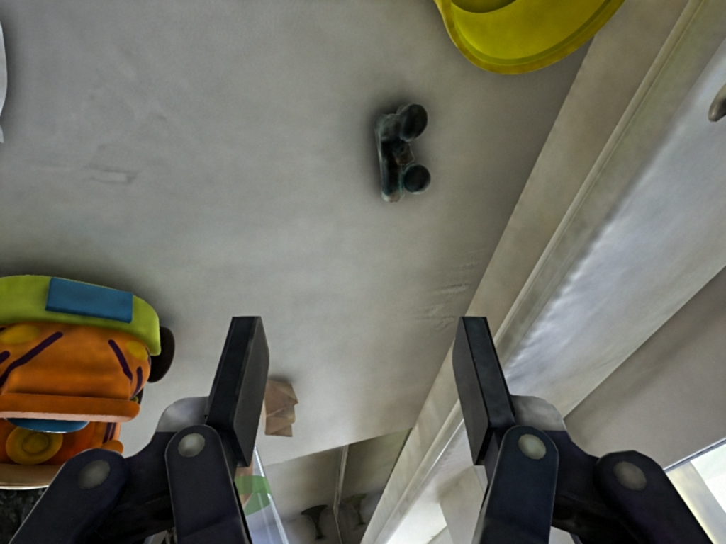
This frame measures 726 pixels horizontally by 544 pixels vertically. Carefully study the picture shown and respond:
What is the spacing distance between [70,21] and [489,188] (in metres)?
0.183

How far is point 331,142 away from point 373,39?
43 millimetres

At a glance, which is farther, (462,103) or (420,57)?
(462,103)

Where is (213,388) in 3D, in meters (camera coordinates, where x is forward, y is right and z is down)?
(0.115, -0.037, 0.029)

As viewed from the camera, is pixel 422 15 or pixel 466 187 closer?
pixel 422 15

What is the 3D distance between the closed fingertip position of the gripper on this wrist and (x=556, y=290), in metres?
0.083

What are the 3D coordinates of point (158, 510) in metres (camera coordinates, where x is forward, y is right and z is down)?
(0.099, -0.044, 0.051)

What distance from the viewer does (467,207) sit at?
0.797 ft

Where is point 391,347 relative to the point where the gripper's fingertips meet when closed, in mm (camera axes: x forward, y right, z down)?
(198, 21, 40)

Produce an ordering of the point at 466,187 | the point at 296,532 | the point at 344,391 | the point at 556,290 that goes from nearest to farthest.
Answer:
the point at 556,290 < the point at 466,187 < the point at 344,391 < the point at 296,532

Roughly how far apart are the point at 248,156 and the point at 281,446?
332mm

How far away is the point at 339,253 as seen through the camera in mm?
243

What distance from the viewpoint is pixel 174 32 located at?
0.141 m

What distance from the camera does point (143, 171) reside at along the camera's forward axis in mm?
175

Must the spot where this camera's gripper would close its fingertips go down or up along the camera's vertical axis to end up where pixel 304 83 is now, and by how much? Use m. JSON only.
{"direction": "up", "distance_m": 0.083}

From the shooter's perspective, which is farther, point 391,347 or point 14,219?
point 391,347

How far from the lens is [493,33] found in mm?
149

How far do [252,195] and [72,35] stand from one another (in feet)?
0.269

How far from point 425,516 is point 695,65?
50.4cm

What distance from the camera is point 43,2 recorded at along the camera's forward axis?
4.98 inches

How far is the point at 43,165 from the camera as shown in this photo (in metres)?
0.162

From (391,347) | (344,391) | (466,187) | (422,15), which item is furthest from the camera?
(344,391)

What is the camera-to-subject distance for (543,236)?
0.234 m

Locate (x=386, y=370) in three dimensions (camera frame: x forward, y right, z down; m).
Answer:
(0.372, 0.019, 0.079)

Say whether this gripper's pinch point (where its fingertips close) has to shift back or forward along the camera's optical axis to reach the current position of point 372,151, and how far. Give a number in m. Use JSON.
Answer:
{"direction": "forward", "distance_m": 0.052}

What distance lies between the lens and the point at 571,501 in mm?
98

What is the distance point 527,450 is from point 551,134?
164mm
